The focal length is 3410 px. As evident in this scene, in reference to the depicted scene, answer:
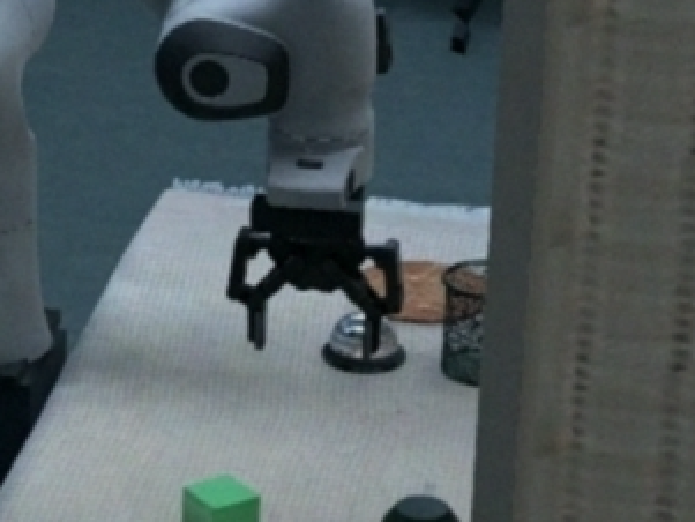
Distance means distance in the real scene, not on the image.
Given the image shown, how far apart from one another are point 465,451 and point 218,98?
639 mm

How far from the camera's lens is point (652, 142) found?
2.219 meters

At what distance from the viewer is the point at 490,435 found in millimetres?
2308

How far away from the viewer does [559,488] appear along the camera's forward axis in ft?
7.617

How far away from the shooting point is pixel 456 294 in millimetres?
3374

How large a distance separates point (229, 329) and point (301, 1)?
828mm

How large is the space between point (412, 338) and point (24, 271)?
1.354 ft

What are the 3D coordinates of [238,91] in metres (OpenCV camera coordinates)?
(-0.087, -0.137, 2.747)

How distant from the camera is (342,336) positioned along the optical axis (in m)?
3.426

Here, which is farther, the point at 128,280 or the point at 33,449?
the point at 128,280

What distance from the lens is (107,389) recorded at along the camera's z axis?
11.039 feet

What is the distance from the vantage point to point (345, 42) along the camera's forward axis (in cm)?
274.4

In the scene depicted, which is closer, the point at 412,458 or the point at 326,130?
the point at 326,130

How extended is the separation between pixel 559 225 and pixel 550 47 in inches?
4.84

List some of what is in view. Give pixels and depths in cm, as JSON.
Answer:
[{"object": "black dice cup", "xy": [421, 520], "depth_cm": 297.9}, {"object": "black mesh pen holder", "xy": [462, 361], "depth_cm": 339.4}]

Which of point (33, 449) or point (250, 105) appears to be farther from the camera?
point (33, 449)

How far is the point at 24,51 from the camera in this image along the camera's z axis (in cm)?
327.6

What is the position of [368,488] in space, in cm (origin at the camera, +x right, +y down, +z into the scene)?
(1.9, 21.2, 318.5)
